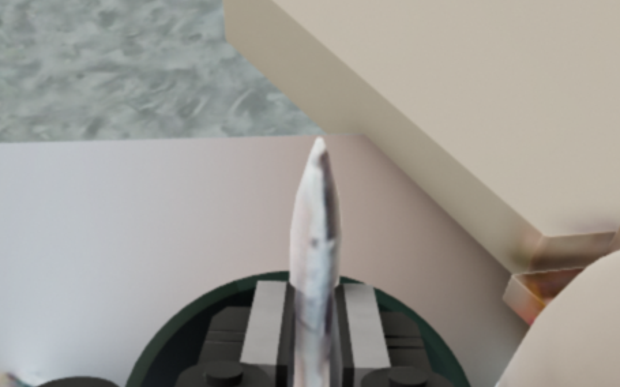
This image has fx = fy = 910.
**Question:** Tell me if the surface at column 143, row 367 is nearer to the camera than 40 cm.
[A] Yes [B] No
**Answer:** [A] Yes

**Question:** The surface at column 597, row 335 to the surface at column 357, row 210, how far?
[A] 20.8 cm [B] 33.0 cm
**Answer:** [A] 20.8 cm

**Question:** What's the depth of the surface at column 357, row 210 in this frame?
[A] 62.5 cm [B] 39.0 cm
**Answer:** [B] 39.0 cm

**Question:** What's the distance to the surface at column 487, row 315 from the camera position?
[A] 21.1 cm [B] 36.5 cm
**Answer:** [B] 36.5 cm

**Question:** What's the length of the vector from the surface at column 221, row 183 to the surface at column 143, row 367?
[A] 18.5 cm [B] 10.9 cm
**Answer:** [A] 18.5 cm

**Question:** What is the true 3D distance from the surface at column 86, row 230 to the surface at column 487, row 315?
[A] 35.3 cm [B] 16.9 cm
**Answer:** [B] 16.9 cm

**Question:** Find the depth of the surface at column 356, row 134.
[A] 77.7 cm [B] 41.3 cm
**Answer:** [B] 41.3 cm

